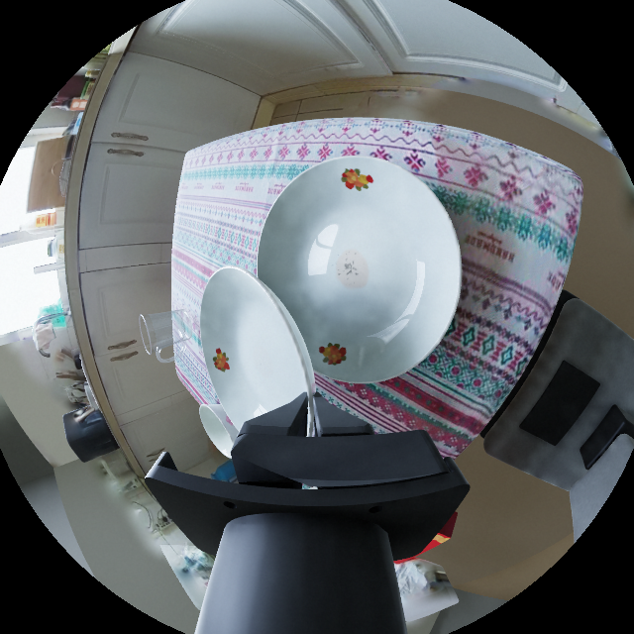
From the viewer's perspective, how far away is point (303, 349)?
0.140 metres

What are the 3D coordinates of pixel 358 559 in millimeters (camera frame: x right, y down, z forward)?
(10, 59, 35)

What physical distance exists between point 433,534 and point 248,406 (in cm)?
22.2

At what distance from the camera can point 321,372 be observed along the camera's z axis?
199mm

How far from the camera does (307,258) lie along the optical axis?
0.718 ft

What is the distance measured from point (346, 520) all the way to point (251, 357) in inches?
7.64

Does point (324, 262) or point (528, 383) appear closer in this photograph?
point (324, 262)

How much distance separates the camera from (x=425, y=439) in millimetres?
67

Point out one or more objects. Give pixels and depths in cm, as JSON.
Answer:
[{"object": "clear mug", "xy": [152, 326], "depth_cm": 35.2}, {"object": "white deep plate", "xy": [387, 285], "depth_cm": 17.8}]

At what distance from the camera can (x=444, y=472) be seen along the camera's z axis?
52 millimetres

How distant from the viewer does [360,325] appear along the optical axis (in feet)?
0.659

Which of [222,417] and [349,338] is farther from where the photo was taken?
[222,417]

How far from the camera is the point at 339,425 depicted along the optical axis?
80mm

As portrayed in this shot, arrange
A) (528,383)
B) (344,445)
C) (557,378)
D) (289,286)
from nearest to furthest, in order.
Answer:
1. (344,445)
2. (289,286)
3. (557,378)
4. (528,383)

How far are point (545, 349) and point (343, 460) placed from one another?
61.2 centimetres

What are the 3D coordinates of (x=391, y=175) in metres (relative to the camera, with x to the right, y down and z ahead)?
(0.051, -0.097, 0.136)

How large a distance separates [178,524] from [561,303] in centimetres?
72.1

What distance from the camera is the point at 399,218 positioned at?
0.159 metres
